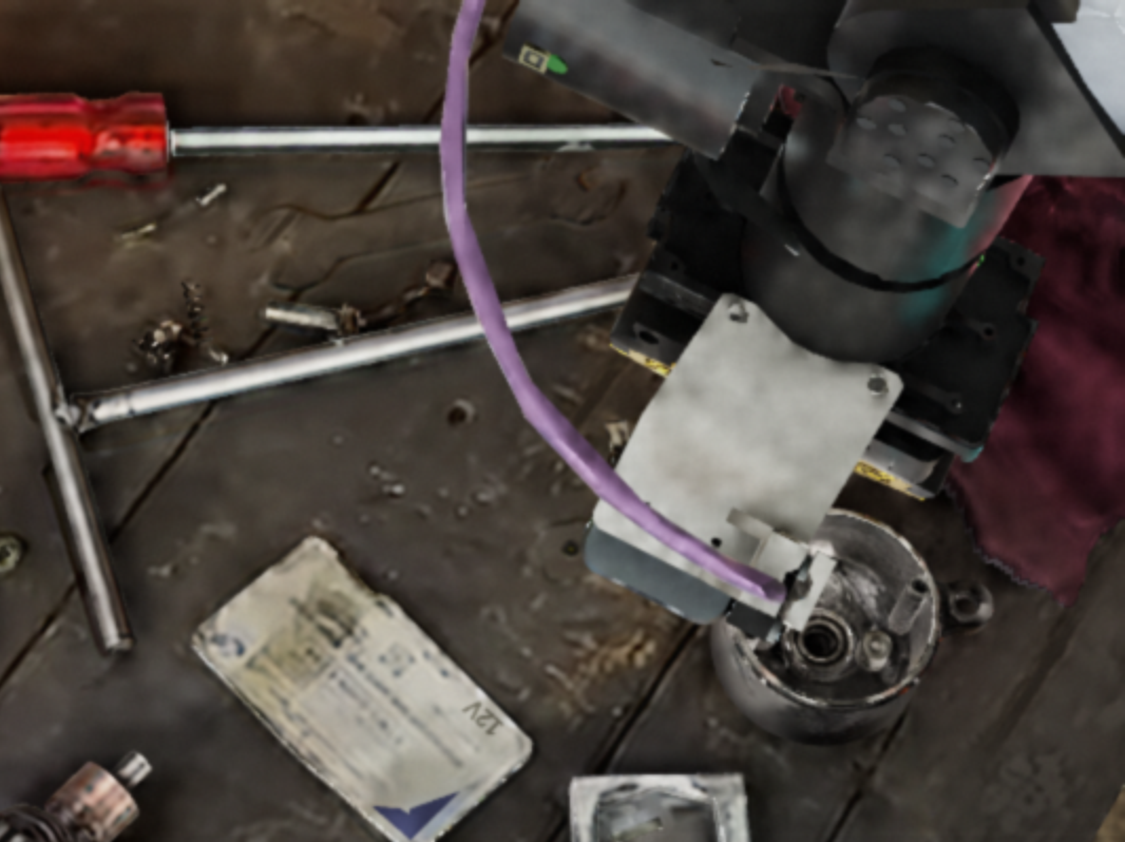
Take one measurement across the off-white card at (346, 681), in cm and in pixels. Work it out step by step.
Physical size ≈ 8.7 cm
Edge pixels: (250, 584), (473, 808)
Apparent size = sqrt((473 - 250)^2 + (808 - 584)^2) = 316 px
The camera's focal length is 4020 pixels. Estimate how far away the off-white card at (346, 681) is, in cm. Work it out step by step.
Depth = focal length * physical size / apparent size = 4020 * 8.7 / 316 = 110.7 cm
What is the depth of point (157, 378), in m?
1.125
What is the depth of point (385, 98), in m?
1.168
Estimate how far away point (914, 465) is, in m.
1.038
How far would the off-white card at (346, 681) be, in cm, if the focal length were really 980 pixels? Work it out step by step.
Depth = focal length * physical size / apparent size = 980 * 8.7 / 316 = 27.0 cm
